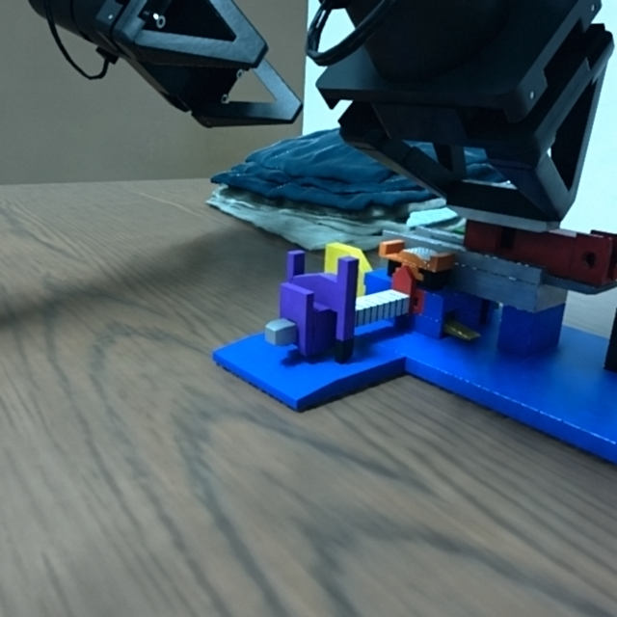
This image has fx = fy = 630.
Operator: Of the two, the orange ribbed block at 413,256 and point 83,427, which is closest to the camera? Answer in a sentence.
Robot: The closer one is point 83,427.
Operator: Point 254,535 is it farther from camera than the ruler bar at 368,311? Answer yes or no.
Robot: No.
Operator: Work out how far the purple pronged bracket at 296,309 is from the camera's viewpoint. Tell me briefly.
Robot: 30.1 cm.
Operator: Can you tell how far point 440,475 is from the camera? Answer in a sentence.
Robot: Its depth is about 23.9 cm.
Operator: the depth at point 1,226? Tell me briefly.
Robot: 62.0 cm or so.
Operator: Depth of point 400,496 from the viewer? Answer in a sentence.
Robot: Point 400,496 sits about 22.5 cm away.
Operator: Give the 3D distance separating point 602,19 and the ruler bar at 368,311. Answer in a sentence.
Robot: The distance is about 55.2 cm.
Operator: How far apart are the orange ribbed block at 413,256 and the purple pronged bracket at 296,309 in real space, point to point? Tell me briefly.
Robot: Around 8.7 cm.
